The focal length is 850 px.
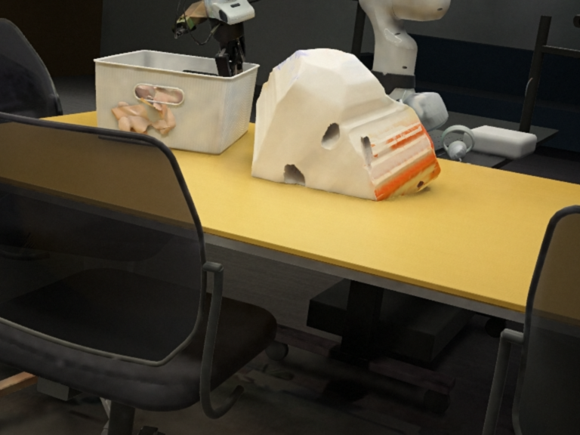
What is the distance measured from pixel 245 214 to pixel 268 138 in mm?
268

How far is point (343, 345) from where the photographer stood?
2434 mm

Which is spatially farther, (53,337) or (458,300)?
(53,337)

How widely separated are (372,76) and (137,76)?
47.6 cm

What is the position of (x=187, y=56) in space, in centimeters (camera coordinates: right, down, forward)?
(-24.5, -38.7, 202.8)

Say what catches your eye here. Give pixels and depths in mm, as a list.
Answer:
- chair [136, 262]: 1238 mm
- white plastic bin [221, 109]: 1680 mm
- white bag [325, 142]: 1512 mm

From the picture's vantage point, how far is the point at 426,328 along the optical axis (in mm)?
2453

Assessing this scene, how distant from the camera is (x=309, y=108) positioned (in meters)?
1.502

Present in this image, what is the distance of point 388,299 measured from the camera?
2.651 meters

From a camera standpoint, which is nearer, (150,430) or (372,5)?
(150,430)

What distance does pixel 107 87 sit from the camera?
1.695 metres

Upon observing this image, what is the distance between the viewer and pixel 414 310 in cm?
258.7

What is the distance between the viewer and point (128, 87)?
168.8cm

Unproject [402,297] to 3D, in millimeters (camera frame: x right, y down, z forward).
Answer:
(355, 252, 2687)

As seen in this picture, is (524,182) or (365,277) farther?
(524,182)

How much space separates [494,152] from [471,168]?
35.5 cm

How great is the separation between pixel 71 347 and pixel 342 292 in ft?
4.669

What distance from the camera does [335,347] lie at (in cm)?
246.9
